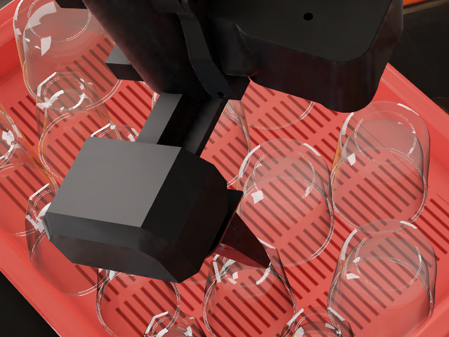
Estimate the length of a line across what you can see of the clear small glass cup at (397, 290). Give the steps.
Actual span ≈ 5.3 cm
Opposite edges: (334, 272), (434, 301)
Apparent span = √((434 − 334)² + (301 − 272)²) = 104 px
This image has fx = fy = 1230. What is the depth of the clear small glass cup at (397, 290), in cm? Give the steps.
Depth = focal length × actual span ÷ apparent span = 1230 × 5.3 ÷ 104 = 62.7 cm
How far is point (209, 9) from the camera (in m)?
0.41
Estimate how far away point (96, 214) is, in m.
0.43
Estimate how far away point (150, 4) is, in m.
0.41
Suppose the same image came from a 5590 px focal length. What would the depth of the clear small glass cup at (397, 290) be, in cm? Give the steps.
Depth = focal length × actual span ÷ apparent span = 5590 × 5.3 ÷ 104 = 284.9 cm
